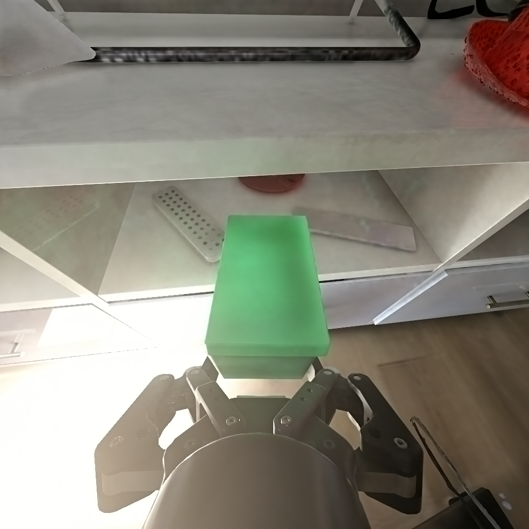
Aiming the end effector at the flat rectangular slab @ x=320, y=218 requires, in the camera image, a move up.
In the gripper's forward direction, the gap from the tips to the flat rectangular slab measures 17.9 centimetres.
